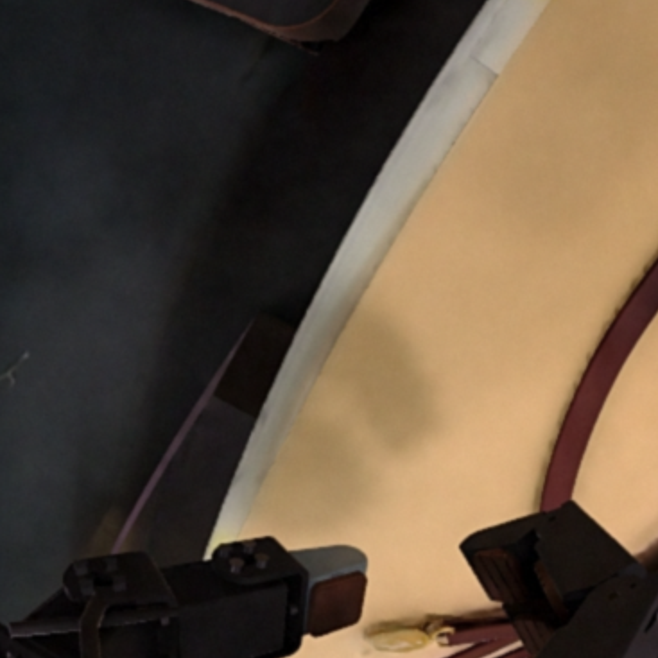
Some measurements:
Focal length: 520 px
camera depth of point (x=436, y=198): 18.4 cm
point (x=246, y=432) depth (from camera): 76.0 cm
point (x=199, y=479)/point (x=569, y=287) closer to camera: point (x=569, y=287)
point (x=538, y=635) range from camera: 12.0 cm
